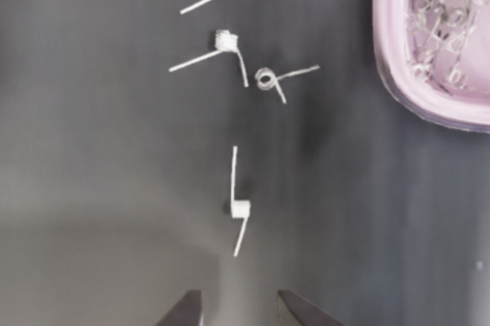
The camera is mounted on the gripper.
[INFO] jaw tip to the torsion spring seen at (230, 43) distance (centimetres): 5
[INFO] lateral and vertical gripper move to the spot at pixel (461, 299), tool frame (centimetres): right 5 and down 1
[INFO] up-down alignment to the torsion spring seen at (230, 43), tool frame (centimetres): up 5
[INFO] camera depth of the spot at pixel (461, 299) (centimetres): 15
